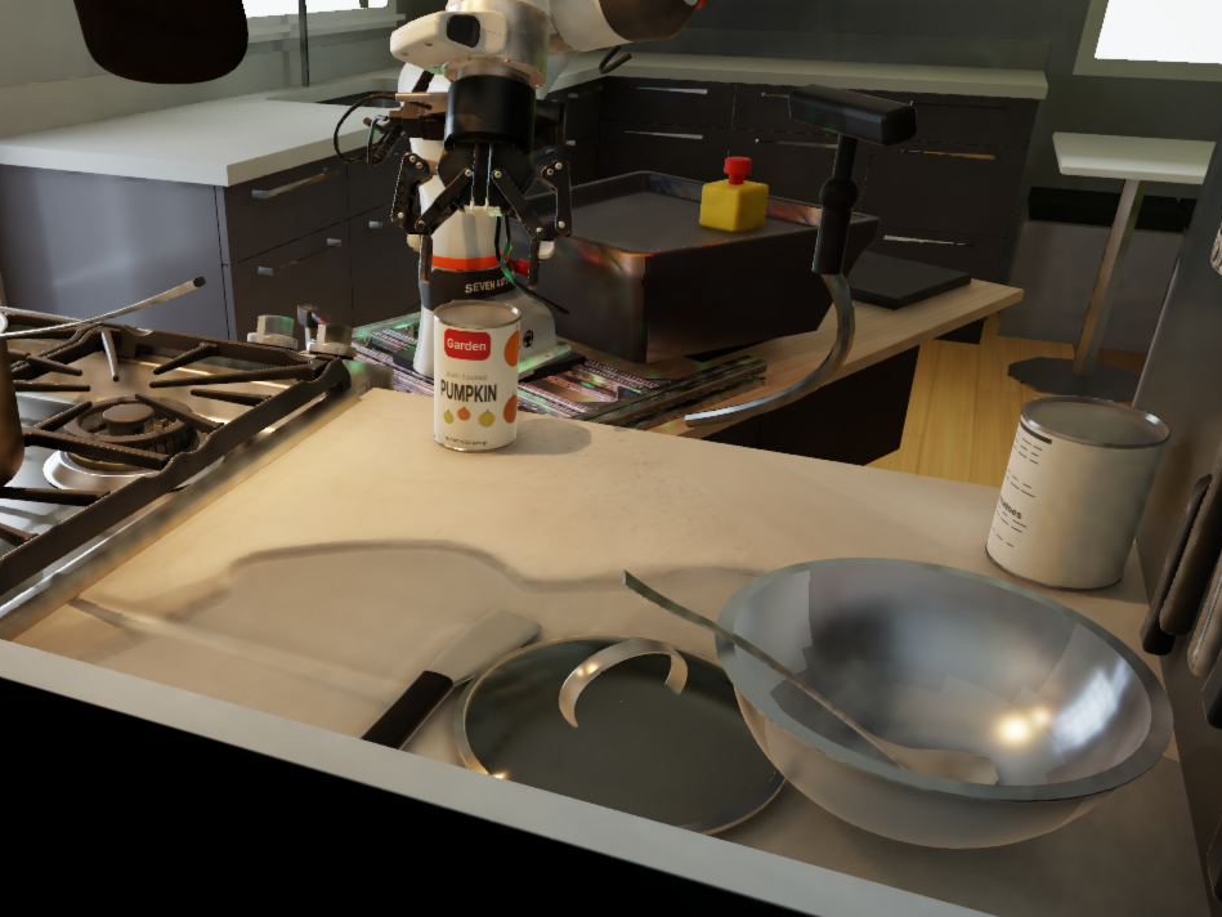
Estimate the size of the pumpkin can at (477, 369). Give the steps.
Real span ≈ 13.5 cm
Edges: (477, 300), (477, 453)
Span in the image = 453 − 300 = 153 px
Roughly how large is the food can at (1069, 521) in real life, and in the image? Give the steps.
Real span ≈ 14.3 cm
Edges: (1051, 589), (1102, 399)
Span in the image = √((1102 − 1051)² + (589 − 399)²) = 197 px
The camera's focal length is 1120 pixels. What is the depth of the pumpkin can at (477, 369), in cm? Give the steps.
Depth = focal length × real span ÷ span in the image = 1120 × 13.5 ÷ 153 = 98.8 cm
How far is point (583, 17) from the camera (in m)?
0.955
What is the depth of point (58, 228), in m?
2.413
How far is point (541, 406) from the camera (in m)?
1.417
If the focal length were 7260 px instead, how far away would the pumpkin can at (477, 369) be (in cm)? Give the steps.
Depth = focal length × real span ÷ span in the image = 7260 × 13.5 ÷ 153 = 640.6 cm
